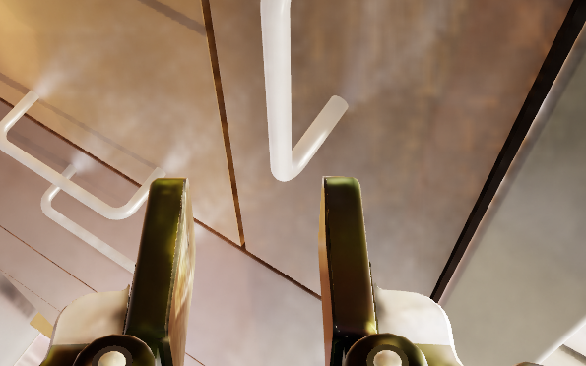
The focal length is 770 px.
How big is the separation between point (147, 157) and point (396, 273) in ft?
0.517

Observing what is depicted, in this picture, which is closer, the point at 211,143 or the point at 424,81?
the point at 424,81

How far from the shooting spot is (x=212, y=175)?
387 mm

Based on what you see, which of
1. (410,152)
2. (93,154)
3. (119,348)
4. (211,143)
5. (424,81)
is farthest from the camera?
(93,154)

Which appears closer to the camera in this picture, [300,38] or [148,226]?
[148,226]

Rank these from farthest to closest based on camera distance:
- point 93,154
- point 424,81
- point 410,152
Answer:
point 93,154, point 410,152, point 424,81

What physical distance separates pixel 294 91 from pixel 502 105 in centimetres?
8.3

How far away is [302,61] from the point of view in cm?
25.2

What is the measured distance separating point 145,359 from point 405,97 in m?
0.145

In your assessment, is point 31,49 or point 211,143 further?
point 31,49

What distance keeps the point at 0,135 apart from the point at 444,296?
0.283 metres

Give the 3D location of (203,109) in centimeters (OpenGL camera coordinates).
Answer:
(-3.8, 3.1, -32.8)

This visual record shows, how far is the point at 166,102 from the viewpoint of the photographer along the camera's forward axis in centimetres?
34.6

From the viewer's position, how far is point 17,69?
434mm

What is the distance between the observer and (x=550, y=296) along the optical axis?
22.4 centimetres

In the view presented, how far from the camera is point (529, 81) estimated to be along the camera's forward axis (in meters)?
0.197

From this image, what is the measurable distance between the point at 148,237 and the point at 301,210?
8.84 inches

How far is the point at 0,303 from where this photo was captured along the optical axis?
5.873 feet

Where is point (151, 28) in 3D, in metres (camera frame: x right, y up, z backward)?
(-0.055, 0.060, -0.295)

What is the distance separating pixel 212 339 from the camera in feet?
2.478

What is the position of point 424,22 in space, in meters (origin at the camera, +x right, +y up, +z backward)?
(0.035, 0.042, -0.202)

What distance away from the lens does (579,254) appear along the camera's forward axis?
0.197 metres

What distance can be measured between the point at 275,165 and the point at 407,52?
51 millimetres
